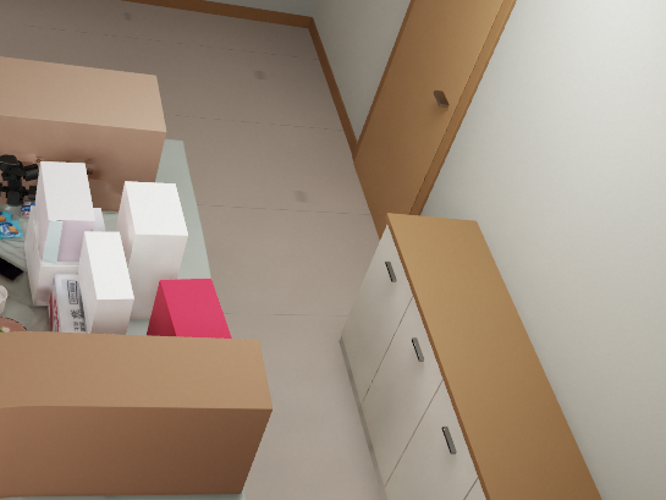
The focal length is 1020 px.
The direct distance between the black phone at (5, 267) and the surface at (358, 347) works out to 1.6 m.
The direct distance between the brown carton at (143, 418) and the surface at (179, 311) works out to 0.6 m.
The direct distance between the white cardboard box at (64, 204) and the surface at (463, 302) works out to 1.6 m.
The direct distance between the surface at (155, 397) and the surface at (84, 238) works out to 0.8 m.
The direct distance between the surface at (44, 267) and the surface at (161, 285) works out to 0.5 m.
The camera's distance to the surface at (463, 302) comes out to 4.2 m.
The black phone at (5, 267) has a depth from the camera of 4.1 m.
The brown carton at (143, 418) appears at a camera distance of 3.2 m.
